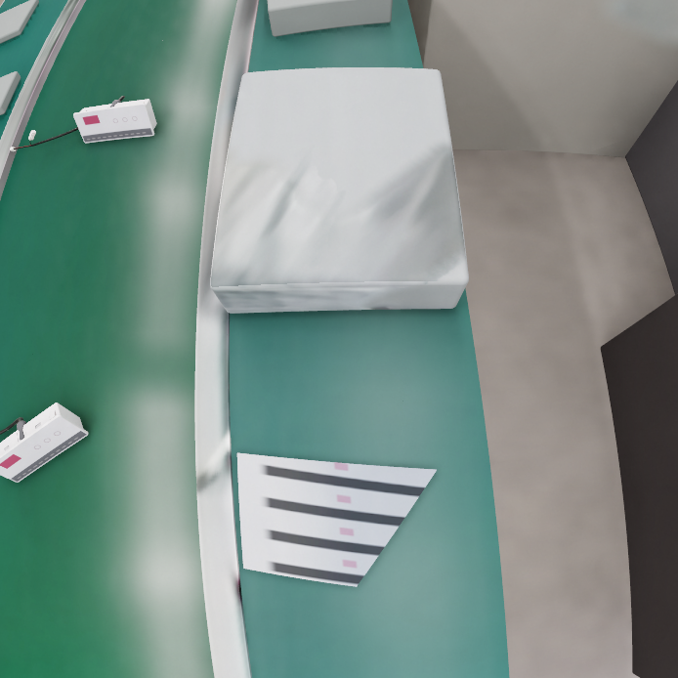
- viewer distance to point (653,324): 102.1cm
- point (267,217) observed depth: 52.7cm
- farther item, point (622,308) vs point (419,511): point (622,308)
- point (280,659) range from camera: 45.7cm
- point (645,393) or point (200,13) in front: point (200,13)
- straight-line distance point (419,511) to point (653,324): 88.7cm
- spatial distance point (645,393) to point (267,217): 105.5cm
